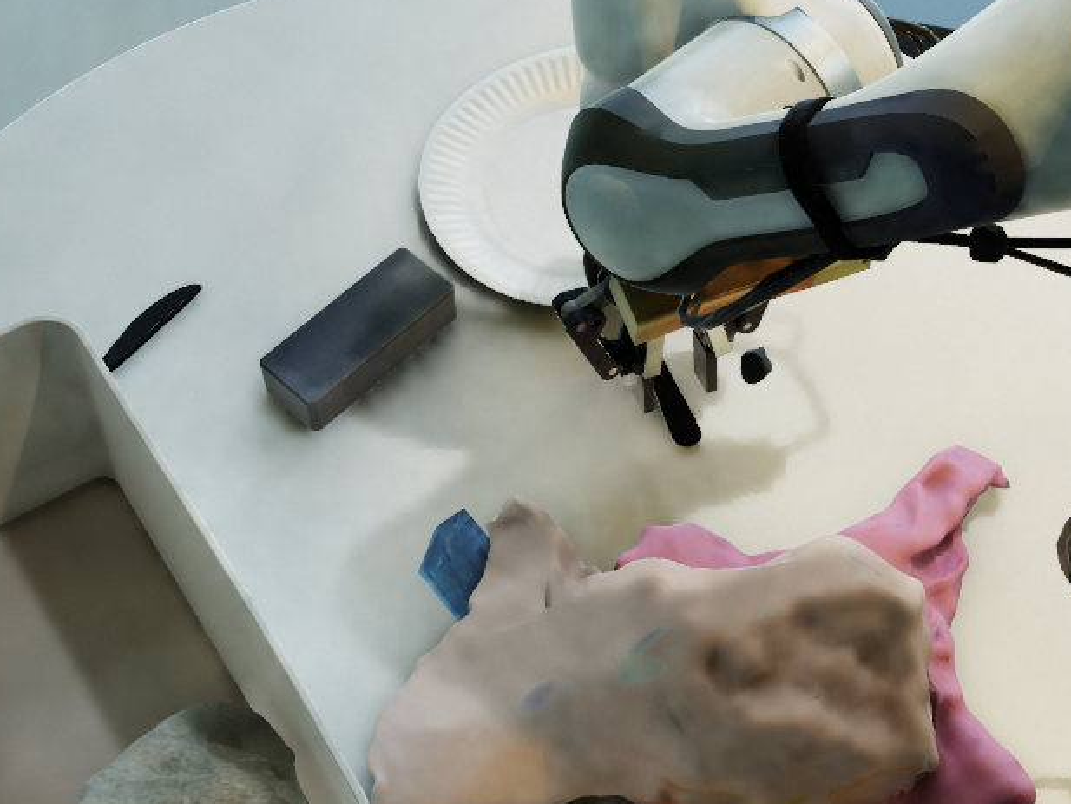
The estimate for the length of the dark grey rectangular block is 0.13 metres.
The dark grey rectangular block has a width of 0.06 metres.
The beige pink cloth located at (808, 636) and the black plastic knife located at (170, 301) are 0.50 metres apart.
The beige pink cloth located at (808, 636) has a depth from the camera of 1.12 metres.
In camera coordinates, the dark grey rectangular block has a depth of 1.30 metres.
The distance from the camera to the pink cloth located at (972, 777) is 1.14 metres.
